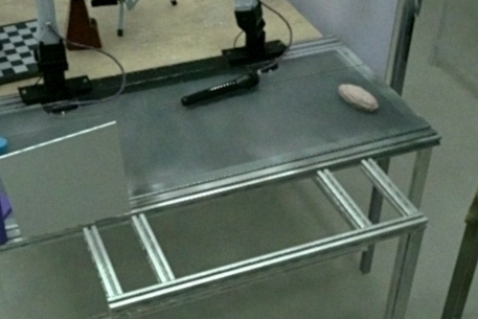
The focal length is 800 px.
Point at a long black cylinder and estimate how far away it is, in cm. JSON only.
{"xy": [198, 97], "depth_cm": 218.8}
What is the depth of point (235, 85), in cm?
223.3
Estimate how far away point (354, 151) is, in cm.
205.6
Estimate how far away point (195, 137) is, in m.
2.084
